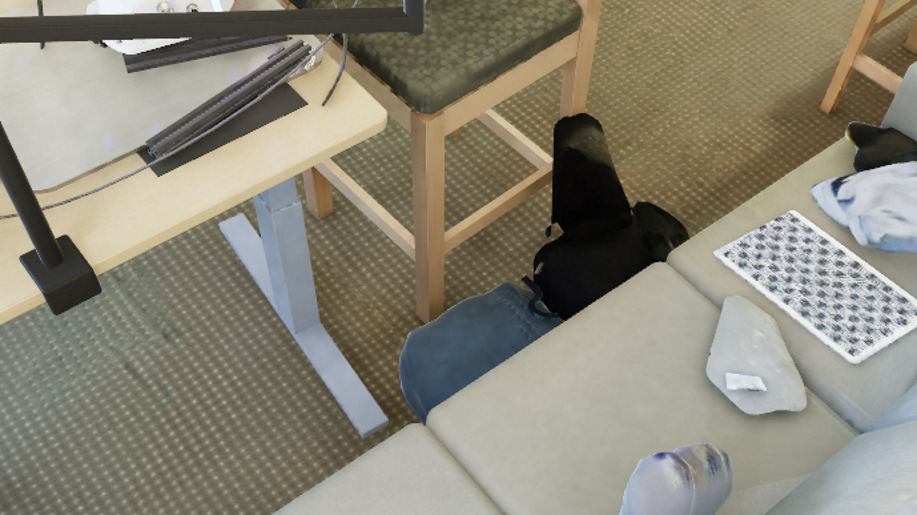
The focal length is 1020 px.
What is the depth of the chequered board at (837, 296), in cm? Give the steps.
Real size: about 33.7 cm
Edges: (750, 231), (895, 340)
Apparent size = sqrt((895 - 750)^2 + (340 - 231)^2) = 181 px
Distance = focal length * real size / apparent size = 1020 * 33.7 / 181 = 189.9 cm
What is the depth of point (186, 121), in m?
1.482
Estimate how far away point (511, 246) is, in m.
2.525
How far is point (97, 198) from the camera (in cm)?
142.5
